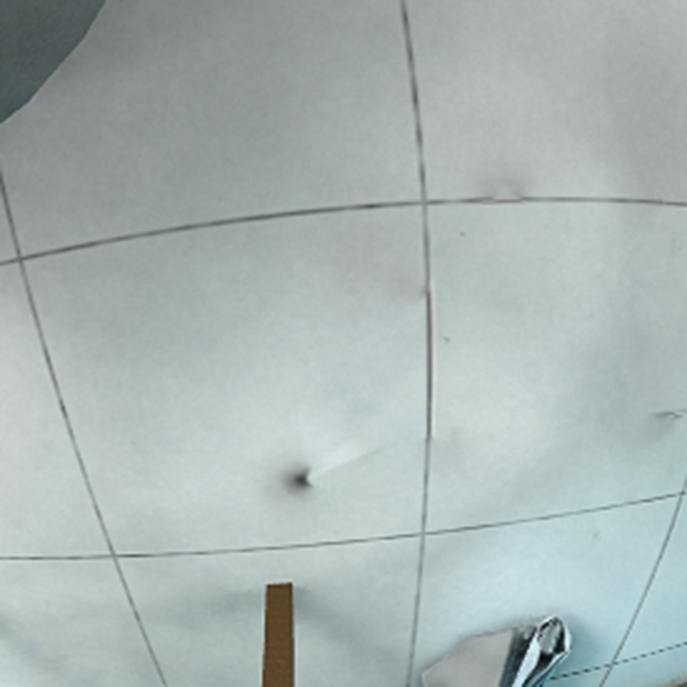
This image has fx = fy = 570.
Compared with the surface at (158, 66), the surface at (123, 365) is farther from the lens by 103 mm.
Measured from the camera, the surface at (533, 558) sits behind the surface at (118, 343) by 174 mm.
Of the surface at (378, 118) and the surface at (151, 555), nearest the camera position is the surface at (378, 118).
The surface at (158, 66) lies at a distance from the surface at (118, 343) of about 281 mm.
